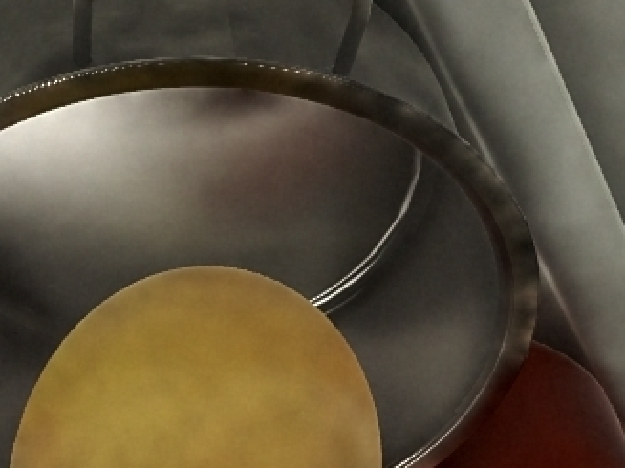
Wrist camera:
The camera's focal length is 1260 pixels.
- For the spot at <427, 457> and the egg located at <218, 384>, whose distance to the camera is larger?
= spot at <427, 457>
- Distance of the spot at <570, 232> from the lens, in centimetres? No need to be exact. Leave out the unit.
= 19
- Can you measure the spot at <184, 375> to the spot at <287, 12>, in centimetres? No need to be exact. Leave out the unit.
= 5
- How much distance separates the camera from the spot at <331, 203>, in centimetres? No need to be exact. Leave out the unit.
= 21
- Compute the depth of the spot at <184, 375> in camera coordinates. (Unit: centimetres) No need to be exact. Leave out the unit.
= 14
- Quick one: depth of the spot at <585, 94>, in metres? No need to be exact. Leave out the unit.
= 0.21
